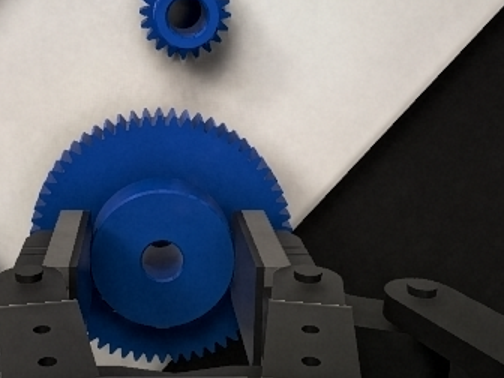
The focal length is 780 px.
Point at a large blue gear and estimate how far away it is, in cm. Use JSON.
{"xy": [173, 305], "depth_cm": 18.0}
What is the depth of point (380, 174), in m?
0.219
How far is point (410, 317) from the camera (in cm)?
12.7
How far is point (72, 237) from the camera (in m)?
0.161
